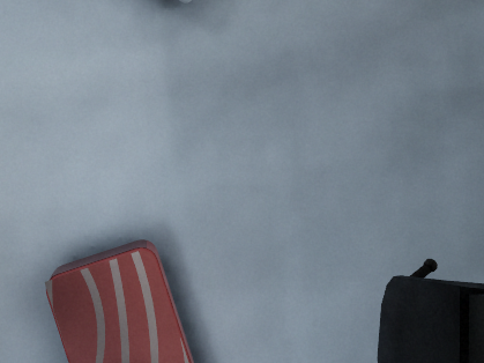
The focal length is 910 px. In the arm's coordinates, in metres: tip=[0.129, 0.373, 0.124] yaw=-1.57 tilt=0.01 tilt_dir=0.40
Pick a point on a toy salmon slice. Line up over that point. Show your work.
Toy salmon slice: pixel (102, 301)
Where the gripper would land: (171, 228)
Offset right in the picture ~ -0.016 m
Offset up in the picture ~ -0.014 m
Picture right, in the arm's axes = (cos(yaw), sin(yaw)) = (cos(-1.57), sin(-1.57)) = (0.001, -1.000)
Picture up, in the arm's axes = (-sin(yaw), cos(yaw)) = (1.000, 0.001)
Move = offset right * picture right + offset up * picture up = -0.016 * (0.001, -1.000) + (-0.014) * (1.000, 0.001) = (-0.014, 0.016) m
New position = tip + move = (0.129, 0.373) + (-0.014, 0.016) = (0.115, 0.389) m
Length of the move = sqrt((-0.014)**2 + 0.016**2) = 0.021 m
Lined up to begin with (within 0.02 m)? 0.021 >= 0.02, so no
